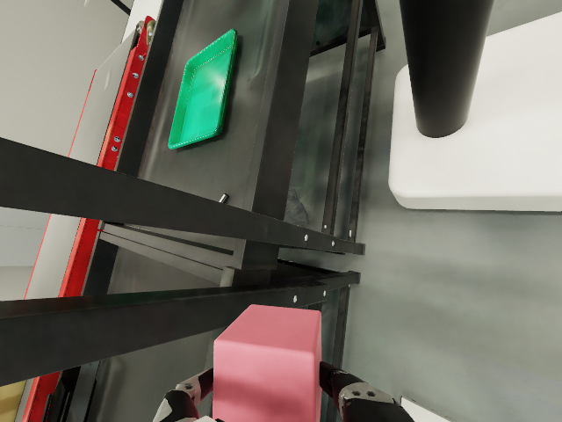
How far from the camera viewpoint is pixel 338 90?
120.4 centimetres

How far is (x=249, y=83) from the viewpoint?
56.7 cm

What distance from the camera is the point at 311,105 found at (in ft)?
4.24

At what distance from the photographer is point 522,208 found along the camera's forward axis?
0.63 meters

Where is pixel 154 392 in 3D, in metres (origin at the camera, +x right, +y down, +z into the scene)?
(-0.316, 0.455, 0.531)

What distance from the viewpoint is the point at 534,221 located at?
681 mm

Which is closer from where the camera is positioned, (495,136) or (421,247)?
(495,136)

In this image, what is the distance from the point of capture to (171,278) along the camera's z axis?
1.937ft

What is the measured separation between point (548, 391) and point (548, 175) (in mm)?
616

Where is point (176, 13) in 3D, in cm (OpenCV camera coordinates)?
(-47.0, -88.3, 94.8)

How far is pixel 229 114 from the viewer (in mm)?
591

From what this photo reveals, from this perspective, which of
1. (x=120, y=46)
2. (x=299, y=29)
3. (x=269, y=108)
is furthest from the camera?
(x=120, y=46)

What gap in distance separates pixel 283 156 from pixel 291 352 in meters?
0.36

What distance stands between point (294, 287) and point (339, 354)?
589mm

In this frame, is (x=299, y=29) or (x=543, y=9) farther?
(x=543, y=9)

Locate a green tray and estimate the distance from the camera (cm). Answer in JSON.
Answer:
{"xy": [204, 101], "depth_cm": 68.1}

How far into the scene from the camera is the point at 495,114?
1.918 feet

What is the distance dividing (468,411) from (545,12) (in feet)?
4.63
